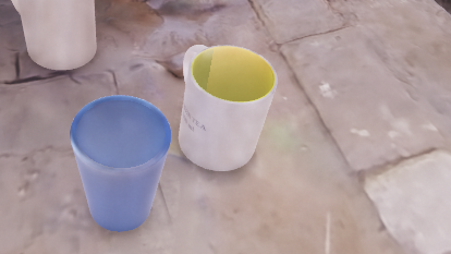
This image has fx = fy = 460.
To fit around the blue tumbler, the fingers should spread 72 mm.
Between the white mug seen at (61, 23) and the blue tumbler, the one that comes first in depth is the blue tumbler.
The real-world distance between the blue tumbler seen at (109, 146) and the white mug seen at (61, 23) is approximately 218 mm.
